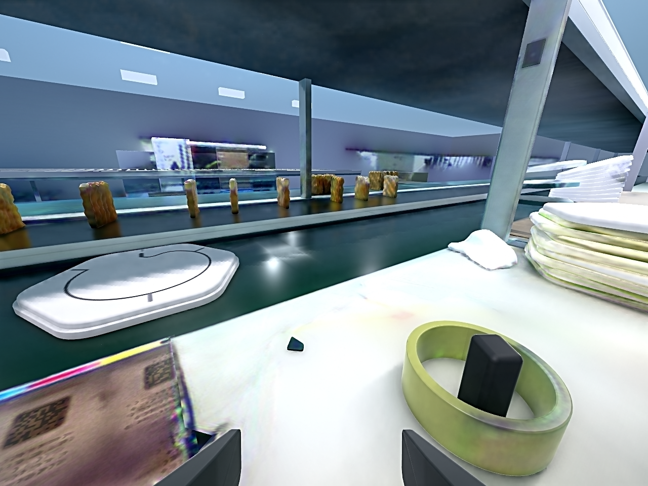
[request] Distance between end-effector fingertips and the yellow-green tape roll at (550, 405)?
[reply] 0.153 meters
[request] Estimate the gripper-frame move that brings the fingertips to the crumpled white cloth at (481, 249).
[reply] right by 0.272 meters, up by 0.039 meters, forward by 0.353 meters
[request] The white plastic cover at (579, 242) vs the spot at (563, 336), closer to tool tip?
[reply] the spot at (563, 336)
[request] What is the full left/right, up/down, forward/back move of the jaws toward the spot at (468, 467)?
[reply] right by 0.078 meters, down by 0.062 meters, forward by 0.058 meters
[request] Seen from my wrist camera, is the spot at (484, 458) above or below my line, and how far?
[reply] down by 0.053 meters
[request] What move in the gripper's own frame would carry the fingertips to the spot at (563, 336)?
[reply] right by 0.230 meters, down by 0.034 meters, forward by 0.163 meters
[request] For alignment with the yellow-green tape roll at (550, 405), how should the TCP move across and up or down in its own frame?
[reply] right by 0.132 meters, down by 0.036 meters
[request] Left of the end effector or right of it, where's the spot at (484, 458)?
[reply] right
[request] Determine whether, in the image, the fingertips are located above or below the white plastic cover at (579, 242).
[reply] below
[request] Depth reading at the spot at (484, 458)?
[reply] 0.129 meters
